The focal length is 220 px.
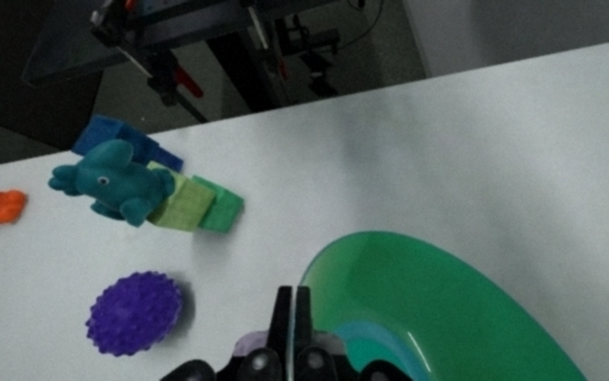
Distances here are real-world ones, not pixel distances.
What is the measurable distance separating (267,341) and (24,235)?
0.565 m

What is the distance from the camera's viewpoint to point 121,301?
219 millimetres

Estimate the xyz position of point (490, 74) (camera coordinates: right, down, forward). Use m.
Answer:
(0.257, -0.160, 0.299)

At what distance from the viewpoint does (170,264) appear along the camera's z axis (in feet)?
1.006

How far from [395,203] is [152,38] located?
0.397 meters

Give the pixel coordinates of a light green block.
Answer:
(187,191)

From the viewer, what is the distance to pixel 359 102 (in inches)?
12.86

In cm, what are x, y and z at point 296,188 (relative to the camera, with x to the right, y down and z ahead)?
(-1.1, -0.3, 30.4)

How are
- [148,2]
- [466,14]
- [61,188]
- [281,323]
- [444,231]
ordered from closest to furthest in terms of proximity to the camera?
[281,323] → [61,188] → [444,231] → [148,2] → [466,14]

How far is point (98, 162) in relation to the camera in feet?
0.519

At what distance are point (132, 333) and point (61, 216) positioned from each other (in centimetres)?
31.4

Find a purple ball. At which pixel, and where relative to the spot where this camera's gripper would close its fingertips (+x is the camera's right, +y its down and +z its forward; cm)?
[123, 308], offset (-17.6, 6.1, 10.5)

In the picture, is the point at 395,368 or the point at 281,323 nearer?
the point at 395,368

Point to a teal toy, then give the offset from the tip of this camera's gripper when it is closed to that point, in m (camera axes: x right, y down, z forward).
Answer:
(112,172), offset (-0.142, -0.072, 0.054)

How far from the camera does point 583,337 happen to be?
202 mm

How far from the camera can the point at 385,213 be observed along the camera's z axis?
270mm

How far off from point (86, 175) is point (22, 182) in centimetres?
47.4

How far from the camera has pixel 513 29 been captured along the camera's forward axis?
1.802 ft

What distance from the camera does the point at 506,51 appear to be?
580mm

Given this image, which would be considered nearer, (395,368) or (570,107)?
(395,368)
